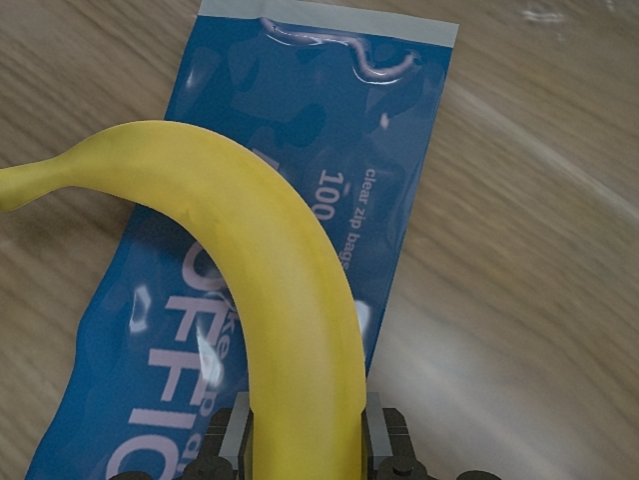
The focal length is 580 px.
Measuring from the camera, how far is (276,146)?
23.9 cm

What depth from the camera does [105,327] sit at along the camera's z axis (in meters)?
0.218

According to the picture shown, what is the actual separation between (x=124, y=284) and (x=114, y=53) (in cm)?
10.8

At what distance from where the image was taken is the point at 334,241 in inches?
9.03

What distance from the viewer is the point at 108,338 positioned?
0.217m

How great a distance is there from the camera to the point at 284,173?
23.5 cm

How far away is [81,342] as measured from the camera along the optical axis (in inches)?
8.55

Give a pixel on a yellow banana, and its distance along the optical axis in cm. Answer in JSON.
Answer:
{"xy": [215, 172], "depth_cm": 18.0}

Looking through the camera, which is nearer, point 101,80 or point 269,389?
point 269,389

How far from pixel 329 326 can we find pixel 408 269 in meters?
0.076

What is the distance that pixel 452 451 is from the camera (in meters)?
0.214

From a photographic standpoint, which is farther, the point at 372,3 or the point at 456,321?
the point at 372,3

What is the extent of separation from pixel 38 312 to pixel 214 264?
2.79 inches

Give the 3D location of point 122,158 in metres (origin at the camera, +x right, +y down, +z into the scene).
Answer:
(-0.064, -0.026, 0.187)

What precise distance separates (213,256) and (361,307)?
67 millimetres

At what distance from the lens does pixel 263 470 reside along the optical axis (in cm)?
16.1

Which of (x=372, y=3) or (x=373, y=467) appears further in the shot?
(x=372, y=3)

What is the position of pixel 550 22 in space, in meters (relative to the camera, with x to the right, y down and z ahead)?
(0.107, -0.101, 0.268)
